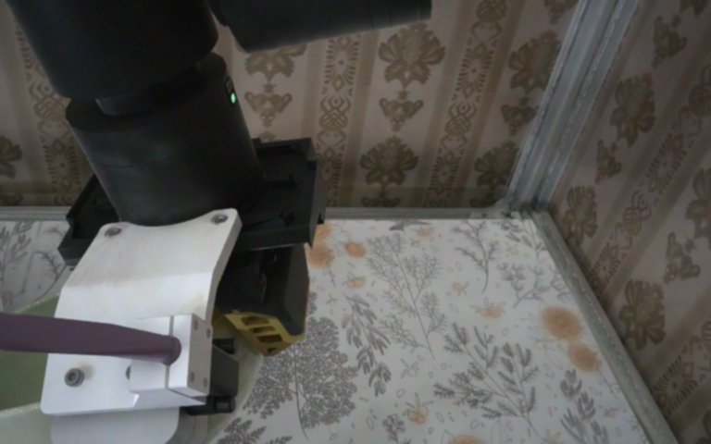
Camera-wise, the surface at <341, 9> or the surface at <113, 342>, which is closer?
The surface at <113, 342>.
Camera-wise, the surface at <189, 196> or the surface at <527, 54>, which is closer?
The surface at <189, 196>.
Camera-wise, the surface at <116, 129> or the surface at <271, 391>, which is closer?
The surface at <116, 129>.
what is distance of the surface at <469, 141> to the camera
About 28.6 in.
